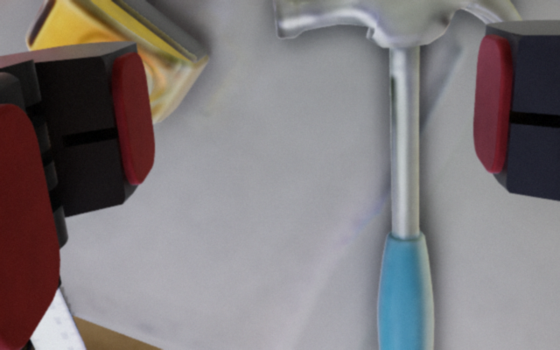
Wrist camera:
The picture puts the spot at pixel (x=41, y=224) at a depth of 0.09 m.
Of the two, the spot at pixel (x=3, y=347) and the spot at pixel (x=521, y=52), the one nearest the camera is the spot at pixel (x=3, y=347).
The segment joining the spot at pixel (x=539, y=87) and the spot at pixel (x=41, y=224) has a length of 0.11 m.
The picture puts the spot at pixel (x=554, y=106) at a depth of 0.12 m.
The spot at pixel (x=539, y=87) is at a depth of 0.12 m.
